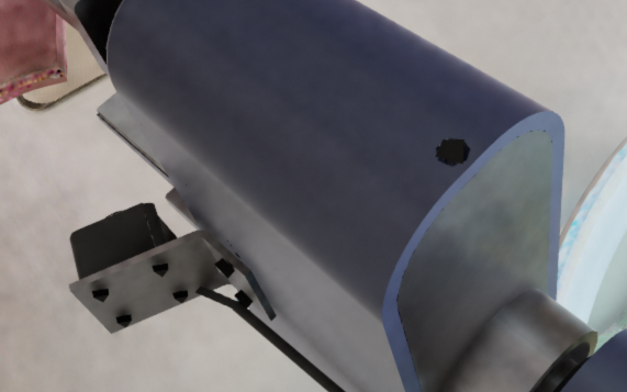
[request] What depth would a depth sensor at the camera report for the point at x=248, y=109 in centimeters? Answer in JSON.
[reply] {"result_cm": 16.0}
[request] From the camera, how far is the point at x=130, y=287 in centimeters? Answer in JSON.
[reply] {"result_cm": 23.2}
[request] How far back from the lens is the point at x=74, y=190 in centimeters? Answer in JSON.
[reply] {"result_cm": 43.1}
